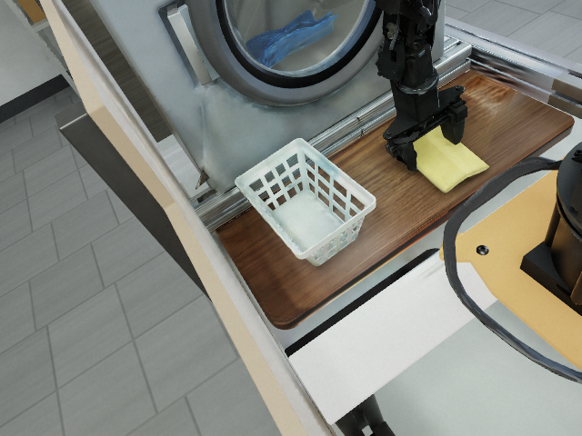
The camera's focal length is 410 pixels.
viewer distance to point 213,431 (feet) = 4
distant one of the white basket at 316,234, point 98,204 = point 98,204
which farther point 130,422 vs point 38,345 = point 38,345
